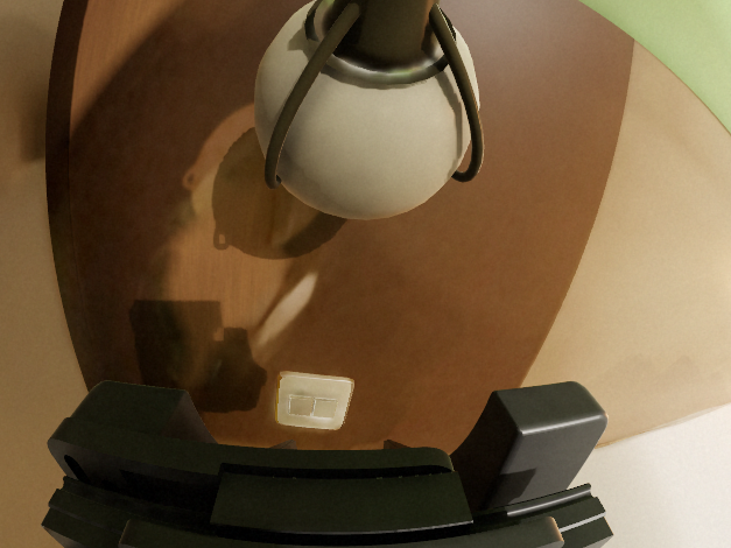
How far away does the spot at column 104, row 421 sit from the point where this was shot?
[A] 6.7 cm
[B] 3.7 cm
[B]

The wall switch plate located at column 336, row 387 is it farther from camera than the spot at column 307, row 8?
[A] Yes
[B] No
[A]

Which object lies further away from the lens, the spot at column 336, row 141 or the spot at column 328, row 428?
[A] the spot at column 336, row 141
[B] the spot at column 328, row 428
[B]

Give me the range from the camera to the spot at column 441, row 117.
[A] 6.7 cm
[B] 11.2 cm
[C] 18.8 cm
[B]

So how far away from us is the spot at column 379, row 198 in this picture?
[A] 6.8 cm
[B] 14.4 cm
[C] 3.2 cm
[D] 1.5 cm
[B]

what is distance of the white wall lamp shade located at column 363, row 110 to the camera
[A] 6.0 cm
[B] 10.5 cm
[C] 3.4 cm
[B]

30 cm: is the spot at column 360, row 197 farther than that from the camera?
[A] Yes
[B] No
[B]

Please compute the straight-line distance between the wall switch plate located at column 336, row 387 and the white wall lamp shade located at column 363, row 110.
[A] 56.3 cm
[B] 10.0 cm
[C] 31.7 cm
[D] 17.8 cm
[C]

